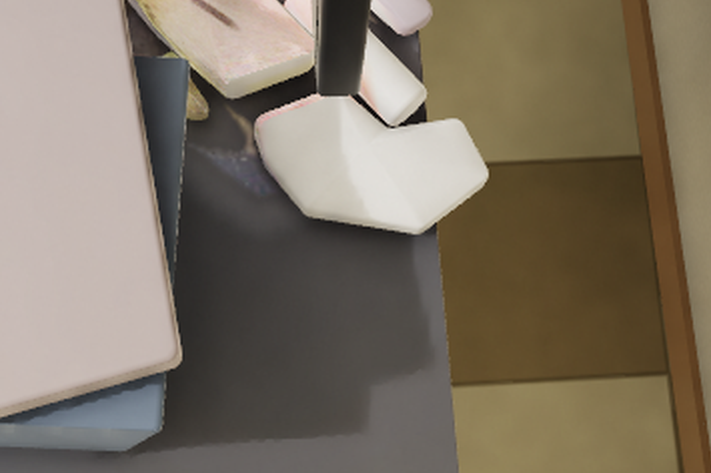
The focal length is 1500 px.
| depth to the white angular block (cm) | 67 |
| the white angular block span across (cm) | 5 |
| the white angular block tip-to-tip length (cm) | 10 |
